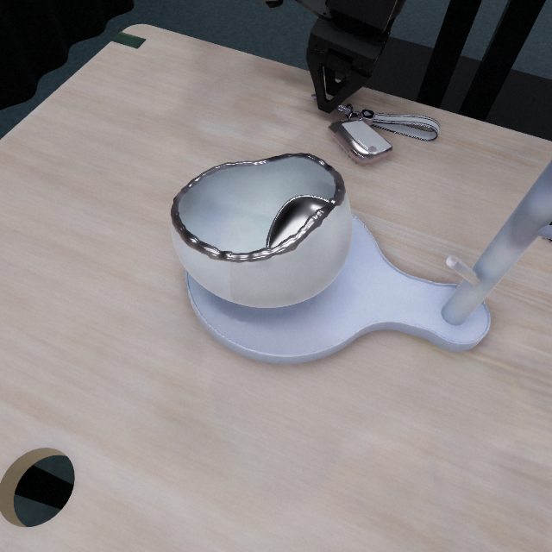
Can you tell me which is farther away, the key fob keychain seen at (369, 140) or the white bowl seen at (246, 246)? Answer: The key fob keychain.
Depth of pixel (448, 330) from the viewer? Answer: Close to 0.371m.
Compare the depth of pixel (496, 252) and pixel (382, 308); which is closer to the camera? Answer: The closer one is pixel (496, 252).
